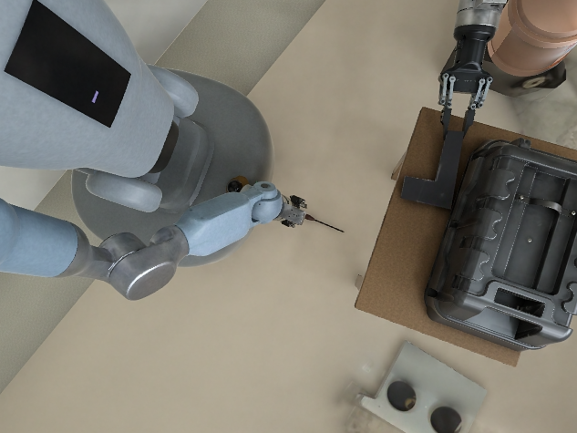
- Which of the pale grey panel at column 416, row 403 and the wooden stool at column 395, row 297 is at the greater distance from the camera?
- The pale grey panel.
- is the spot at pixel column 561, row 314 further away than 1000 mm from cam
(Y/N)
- N.
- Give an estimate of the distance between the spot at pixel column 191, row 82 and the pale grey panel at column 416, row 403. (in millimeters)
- Approximately 1139 mm.
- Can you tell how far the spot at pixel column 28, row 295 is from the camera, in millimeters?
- Approximately 1363 mm.
